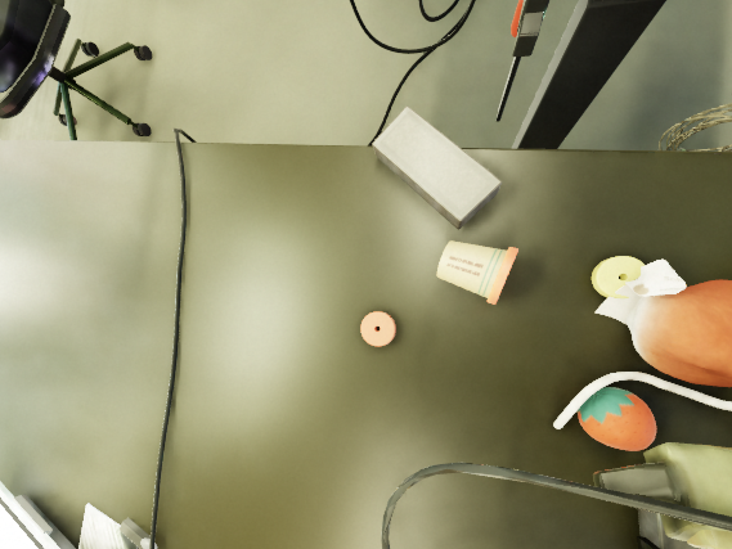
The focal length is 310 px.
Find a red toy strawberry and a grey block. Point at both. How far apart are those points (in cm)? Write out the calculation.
Red toy strawberry: at (603, 408), depth ≈ 23.8 cm
Grey block: at (420, 142), depth ≈ 30.2 cm
Gap across the image ≈ 27.0 cm
Depth gap = 30.2 - 23.8 = 6.4 cm
Straight-line distance = √(gap across the image² + depth gap²) = √(27.0² + 6.4²) = 27.7 cm
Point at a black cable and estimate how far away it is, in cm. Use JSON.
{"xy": [170, 391], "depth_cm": 41.1}
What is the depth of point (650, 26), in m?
0.866
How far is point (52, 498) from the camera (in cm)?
48.3
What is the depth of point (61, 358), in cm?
49.4
